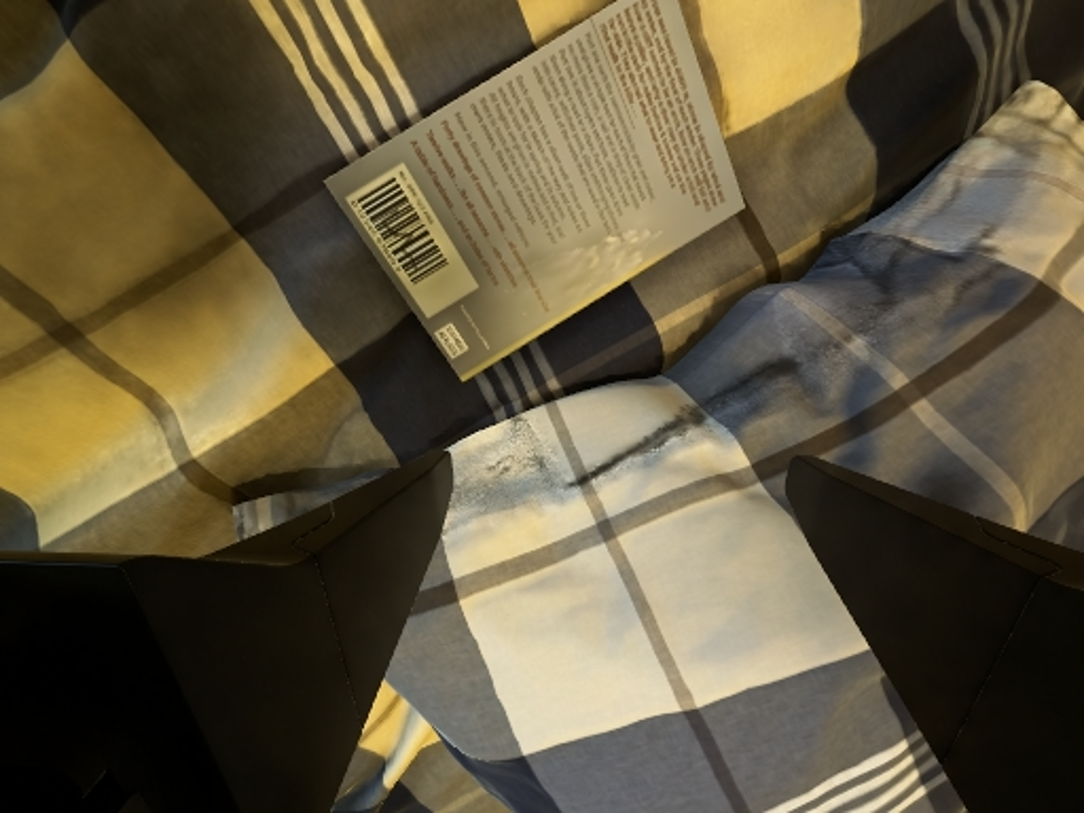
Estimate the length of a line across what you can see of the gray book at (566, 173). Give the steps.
Real span: about 17.1 cm
Opposite edges: (393, 281), (706, 88)
Span in the image = sqrt((706 - 393)^2 + (281 - 88)^2) = 368 px
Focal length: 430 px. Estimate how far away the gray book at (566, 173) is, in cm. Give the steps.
Distance from the camera = focal length * real span / span in the image = 430 * 17.1 / 368 = 20.0 cm
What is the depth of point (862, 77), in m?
0.225
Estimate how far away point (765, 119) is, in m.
0.229
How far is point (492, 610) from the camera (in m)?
0.187
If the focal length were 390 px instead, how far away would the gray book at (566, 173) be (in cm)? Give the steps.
Distance from the camera = focal length * real span / span in the image = 390 * 17.1 / 368 = 18.1 cm
